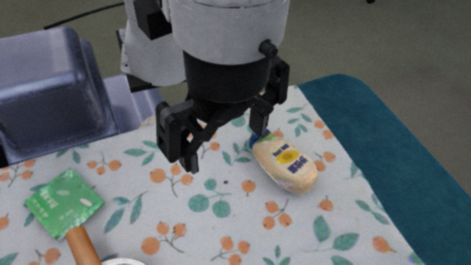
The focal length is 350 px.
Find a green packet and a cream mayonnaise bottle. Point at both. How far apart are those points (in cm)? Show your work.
Green packet: at (72, 209), depth ≈ 54.9 cm
Cream mayonnaise bottle: at (279, 159), depth ≈ 59.1 cm
Gap in the image plane ≈ 34.0 cm
Depth gap = 59.1 − 54.9 = 4.2 cm
Straight-line distance = √(gap in the image plane² + depth gap²) = √(34.0² + 4.2²) = 34.3 cm
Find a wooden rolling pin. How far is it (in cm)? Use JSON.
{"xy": [86, 253], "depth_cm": 45.0}
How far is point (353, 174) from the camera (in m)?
0.626
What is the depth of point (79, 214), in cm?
54.6
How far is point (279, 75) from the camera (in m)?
0.349
